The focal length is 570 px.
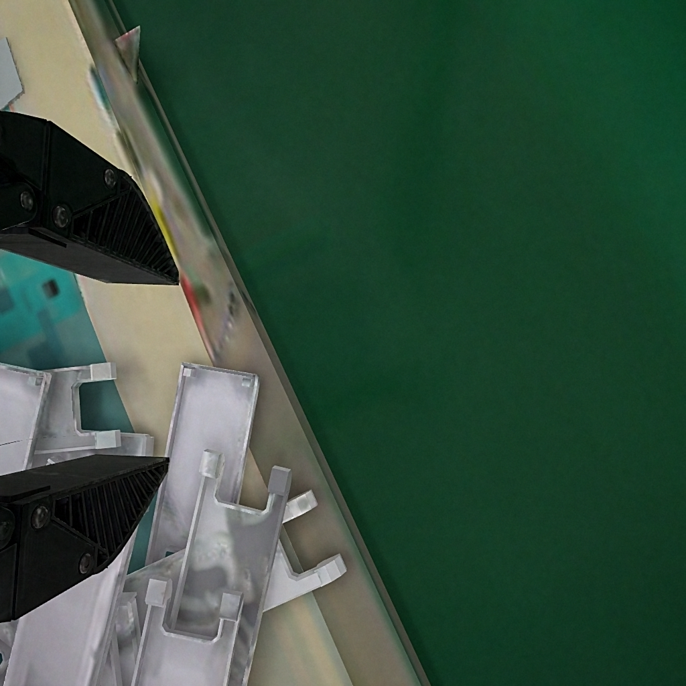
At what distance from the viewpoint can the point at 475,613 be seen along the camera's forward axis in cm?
26.5

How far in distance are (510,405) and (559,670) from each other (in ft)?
0.398

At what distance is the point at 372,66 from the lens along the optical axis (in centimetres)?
29.3

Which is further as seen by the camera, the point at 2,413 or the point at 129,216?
the point at 2,413

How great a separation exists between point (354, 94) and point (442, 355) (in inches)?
5.55

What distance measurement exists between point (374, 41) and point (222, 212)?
0.386 feet

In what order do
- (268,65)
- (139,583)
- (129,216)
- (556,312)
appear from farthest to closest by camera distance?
(268,65) → (556,312) → (139,583) → (129,216)

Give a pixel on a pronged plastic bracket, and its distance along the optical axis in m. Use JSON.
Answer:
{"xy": [281, 584], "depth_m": 0.242}

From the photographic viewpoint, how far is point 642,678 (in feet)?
0.834

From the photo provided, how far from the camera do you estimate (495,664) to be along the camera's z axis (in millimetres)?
263

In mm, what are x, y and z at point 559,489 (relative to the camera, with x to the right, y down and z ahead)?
(101, 68, 265)

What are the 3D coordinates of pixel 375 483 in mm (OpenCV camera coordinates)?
(16, 68, 276)

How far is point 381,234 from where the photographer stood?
0.285m

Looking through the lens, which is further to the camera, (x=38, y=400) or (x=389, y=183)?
(x=389, y=183)

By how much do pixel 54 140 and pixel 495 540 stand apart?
0.239 meters

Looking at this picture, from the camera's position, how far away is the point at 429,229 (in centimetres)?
28.2

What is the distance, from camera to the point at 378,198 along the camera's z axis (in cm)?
28.7

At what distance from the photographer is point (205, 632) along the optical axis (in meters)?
0.243
